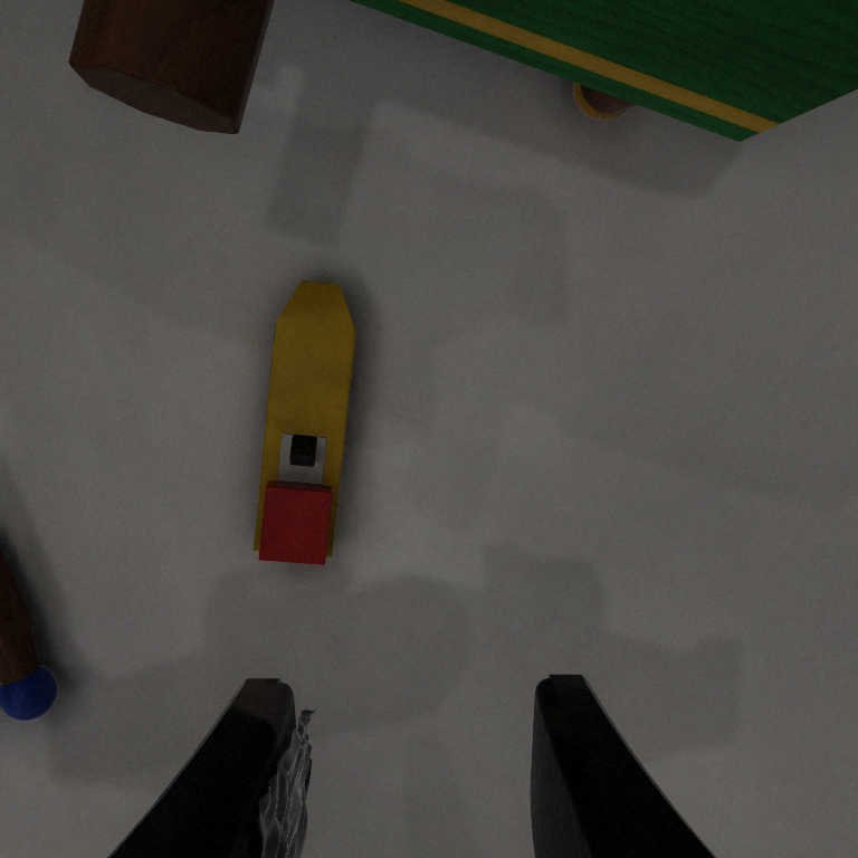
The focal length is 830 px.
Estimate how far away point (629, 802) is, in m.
0.08
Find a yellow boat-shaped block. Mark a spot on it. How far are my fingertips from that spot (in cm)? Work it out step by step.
Where the fingertips would meet: pixel (415, 747), depth ≈ 11.0 cm
Yellow boat-shaped block: pixel (302, 451), depth ≈ 16.3 cm
Ahead = object depth − fingertip depth = 16.3 − 11.0 = 5.3 cm
Right of the fingertips ≈ -2.3 cm
Down from the fingertips ≈ -3.8 cm
Total distance = √(ahead² + right² + down²) = √(5.3² + (-2.3)² + (-3.8)²) = 6.9 cm
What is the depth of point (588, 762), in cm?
8.7
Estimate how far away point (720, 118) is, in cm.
12.5
